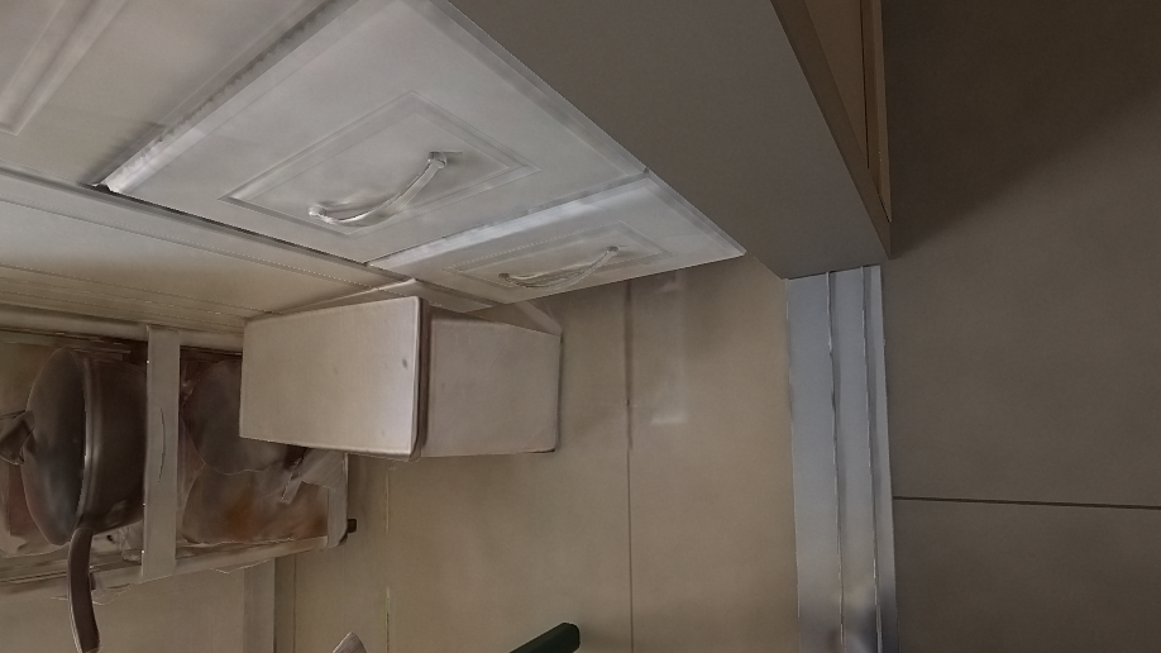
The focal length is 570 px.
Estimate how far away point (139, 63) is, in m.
0.265
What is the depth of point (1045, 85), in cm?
50.1
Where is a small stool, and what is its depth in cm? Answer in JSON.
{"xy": [429, 375], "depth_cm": 60.7}
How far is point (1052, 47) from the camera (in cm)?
49.9
